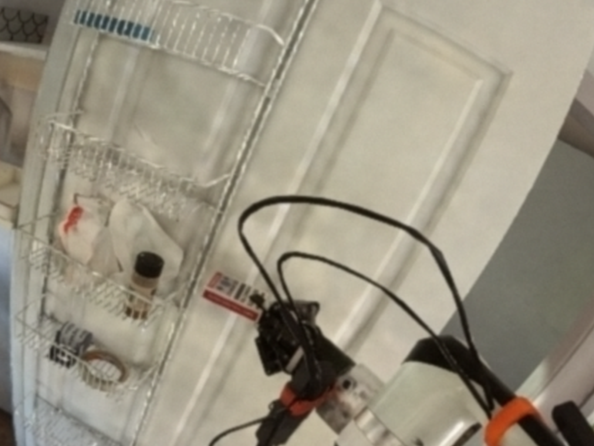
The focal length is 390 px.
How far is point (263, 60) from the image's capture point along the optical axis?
0.543m

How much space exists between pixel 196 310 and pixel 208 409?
0.243 metres

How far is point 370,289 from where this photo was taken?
2.023ft

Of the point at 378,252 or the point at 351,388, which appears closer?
the point at 351,388

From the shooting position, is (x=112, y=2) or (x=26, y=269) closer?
(x=112, y=2)

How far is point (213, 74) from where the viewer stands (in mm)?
550

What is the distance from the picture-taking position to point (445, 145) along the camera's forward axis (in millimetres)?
540

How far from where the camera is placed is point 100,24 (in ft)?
1.401

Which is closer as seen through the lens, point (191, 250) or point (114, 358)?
point (191, 250)

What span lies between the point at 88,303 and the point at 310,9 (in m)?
0.664

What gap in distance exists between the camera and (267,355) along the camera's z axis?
0.529 metres

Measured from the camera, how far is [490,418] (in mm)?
253

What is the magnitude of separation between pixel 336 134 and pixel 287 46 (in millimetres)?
145

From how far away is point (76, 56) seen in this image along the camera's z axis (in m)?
0.555

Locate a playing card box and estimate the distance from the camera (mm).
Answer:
(218,286), 542 mm

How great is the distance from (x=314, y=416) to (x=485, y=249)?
1.449 feet

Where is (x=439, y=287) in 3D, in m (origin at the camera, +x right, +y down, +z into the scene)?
(0.231, 0.097, 0.594)

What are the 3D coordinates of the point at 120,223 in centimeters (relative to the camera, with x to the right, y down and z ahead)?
(-26.9, -0.3, 55.4)
